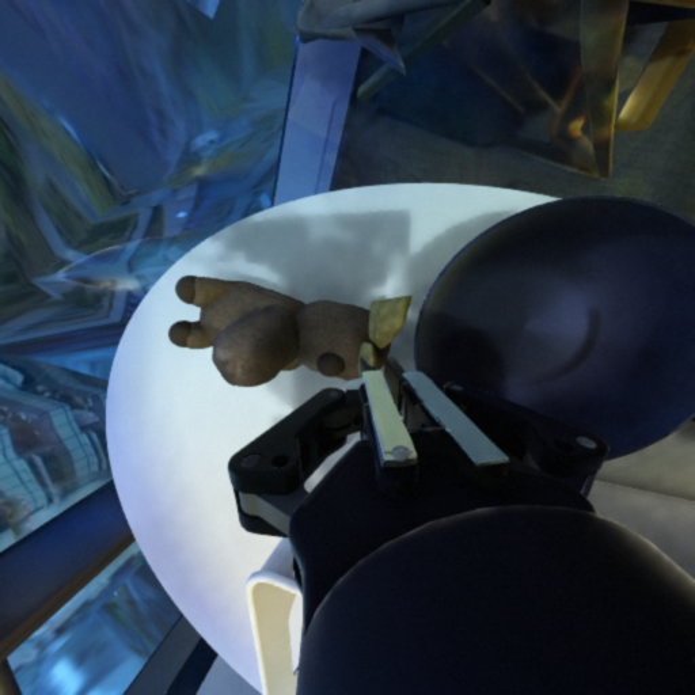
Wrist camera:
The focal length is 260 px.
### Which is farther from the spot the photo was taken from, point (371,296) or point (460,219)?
point (371,296)

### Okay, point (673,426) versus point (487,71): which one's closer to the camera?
point (673,426)

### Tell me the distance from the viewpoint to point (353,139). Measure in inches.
34.6 inches

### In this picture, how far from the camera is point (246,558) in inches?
17.6 inches

